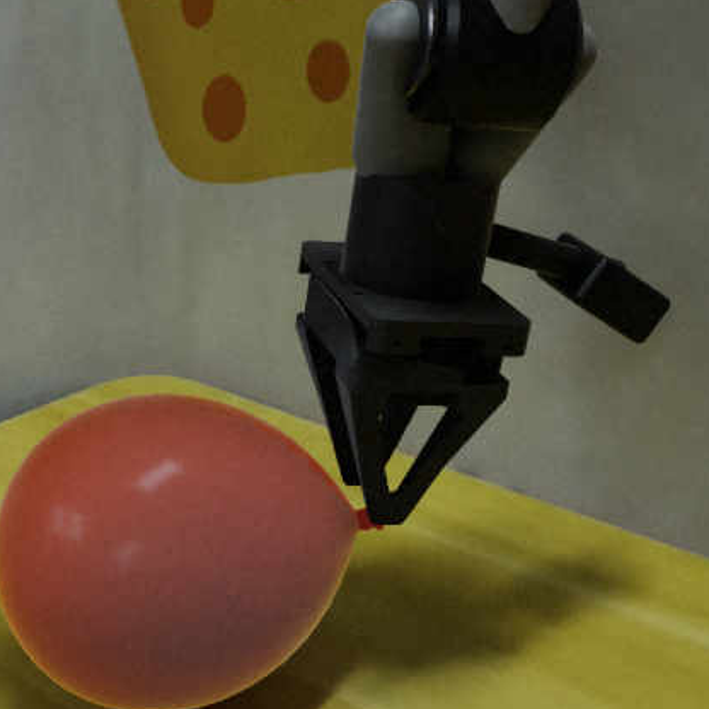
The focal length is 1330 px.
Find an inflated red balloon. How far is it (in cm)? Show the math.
Position in the image: (213, 547)
Edge pixels: (44, 673), (280, 429)
Size in the image = sqrt((280 - 44)^2 + (673 - 429)^2) = 339 px
Actual size: about 13.4 cm
Depth = focal length * actual size / size in the image = 1330 * 13.4 / 339 = 52.6 cm
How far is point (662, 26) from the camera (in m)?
0.559
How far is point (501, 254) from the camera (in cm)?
53.8
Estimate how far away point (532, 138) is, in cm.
50.0
